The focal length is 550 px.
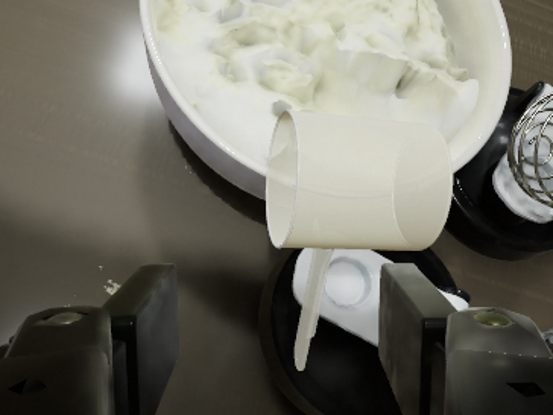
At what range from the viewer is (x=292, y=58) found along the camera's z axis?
9.39 inches

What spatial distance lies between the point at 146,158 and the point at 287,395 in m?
0.129

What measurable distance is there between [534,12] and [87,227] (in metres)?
0.305

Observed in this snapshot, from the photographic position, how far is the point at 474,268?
0.953ft

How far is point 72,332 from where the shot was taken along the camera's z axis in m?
0.069

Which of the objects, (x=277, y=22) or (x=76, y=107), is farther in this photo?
(x=76, y=107)

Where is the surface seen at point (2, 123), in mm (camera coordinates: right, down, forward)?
(-128, -39, 258)

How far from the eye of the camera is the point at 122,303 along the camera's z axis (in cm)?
9.0

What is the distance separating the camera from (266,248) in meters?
0.268

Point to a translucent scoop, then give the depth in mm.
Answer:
(330,199), 163 mm

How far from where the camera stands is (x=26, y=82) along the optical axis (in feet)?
0.876

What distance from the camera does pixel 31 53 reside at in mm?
272

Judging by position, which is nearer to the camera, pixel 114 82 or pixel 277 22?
pixel 277 22

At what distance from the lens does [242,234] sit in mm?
268

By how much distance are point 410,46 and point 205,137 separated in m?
0.111

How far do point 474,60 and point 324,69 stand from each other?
0.078m

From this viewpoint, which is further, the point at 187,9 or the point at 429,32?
the point at 429,32

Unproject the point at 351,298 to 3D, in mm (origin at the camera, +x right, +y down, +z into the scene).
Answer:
(30, 37, 222)
